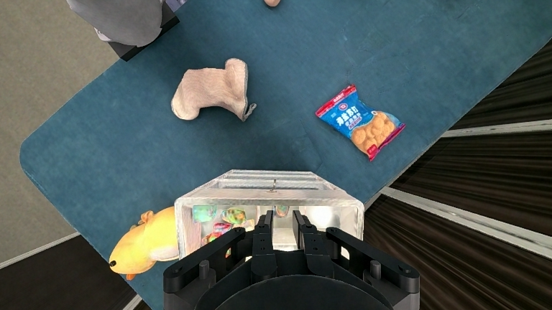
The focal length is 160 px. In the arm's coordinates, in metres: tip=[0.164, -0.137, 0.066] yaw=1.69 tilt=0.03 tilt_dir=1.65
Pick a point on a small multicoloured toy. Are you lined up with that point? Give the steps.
Small multicoloured toy: pixel (237, 215)
Spot straight below the gripper: (281, 214)
Offset right in the image ~ -0.054 m
Offset up in the image ~ -0.005 m
Image right, in the arm's axes = (cos(yaw), sin(yaw)) = (cos(1.69), sin(1.69)) = (-0.119, 0.993)
Image up, in the arm's axes = (-sin(yaw), cos(yaw)) = (-0.993, -0.119)
Move = offset right * image right + offset up * image up = -0.054 * (-0.119, 0.993) + (-0.005) * (-0.993, -0.119) = (0.011, -0.053) m
Goal = tip + move = (0.164, -0.137) + (0.011, -0.053) = (0.175, -0.190) m
Length of the move = sqrt(0.011**2 + (-0.053)**2) = 0.054 m
Lined up (within 0.02 m)? 0.054 >= 0.02, so no
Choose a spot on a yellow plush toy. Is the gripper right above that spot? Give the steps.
Yellow plush toy: pixel (160, 229)
Spot straight below the gripper: (281, 214)
Offset right in the image ~ -0.242 m
Offset up in the image ~ -0.088 m
Image right, in the arm's axes = (cos(yaw), sin(yaw)) = (cos(1.69), sin(1.69)) = (-0.119, 0.993)
Image up, in the arm's axes = (-sin(yaw), cos(yaw)) = (-0.993, -0.119)
Move = offset right * image right + offset up * image up = -0.242 * (-0.119, 0.993) + (-0.088) * (-0.993, -0.119) = (0.116, -0.230) m
Goal = tip + move = (0.164, -0.137) + (0.116, -0.230) = (0.280, -0.367) m
Length of the move = sqrt(0.116**2 + (-0.230)**2) = 0.258 m
Lined up (within 0.02 m)? 0.258 >= 0.02, so no
